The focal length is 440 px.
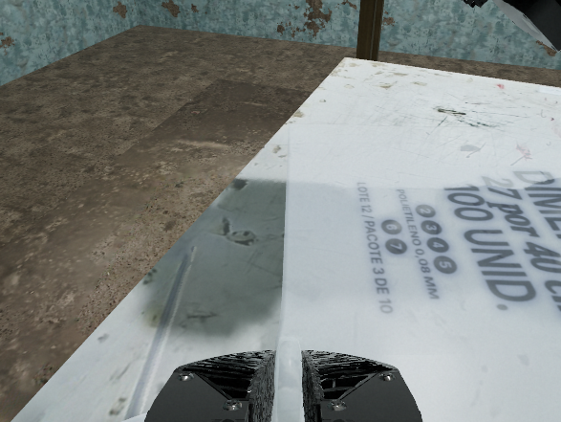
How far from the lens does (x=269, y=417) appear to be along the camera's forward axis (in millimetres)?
155

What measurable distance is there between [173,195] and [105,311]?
513 mm

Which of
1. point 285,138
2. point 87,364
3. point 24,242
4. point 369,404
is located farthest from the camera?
point 24,242

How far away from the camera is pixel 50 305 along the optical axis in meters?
1.264

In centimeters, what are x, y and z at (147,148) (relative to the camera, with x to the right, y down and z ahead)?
(-57.1, -27.8, 189.3)

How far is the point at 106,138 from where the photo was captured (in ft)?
6.460

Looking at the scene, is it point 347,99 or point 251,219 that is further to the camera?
point 347,99

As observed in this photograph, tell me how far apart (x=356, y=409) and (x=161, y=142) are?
6.356ft

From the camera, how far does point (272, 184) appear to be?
0.402 m

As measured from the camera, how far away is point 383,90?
561 millimetres

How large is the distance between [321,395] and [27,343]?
1267mm

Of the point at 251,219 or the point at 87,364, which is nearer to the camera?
the point at 87,364

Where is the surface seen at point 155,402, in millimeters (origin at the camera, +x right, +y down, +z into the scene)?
(-31, 46, 117)

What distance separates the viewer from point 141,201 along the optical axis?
5.284ft

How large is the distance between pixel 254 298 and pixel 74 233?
135.6 centimetres

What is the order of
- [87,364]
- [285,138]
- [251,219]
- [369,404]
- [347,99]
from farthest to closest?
[347,99] > [285,138] > [251,219] > [87,364] > [369,404]

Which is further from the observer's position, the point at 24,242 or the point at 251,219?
the point at 24,242

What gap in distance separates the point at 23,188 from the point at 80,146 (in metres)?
0.318

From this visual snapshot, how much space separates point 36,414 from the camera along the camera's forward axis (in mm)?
249

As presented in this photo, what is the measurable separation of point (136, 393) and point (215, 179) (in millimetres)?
1480

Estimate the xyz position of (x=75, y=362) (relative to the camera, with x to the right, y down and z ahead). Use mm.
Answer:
(-117, 85, 271)

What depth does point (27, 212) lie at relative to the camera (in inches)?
61.96

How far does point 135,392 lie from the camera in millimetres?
256
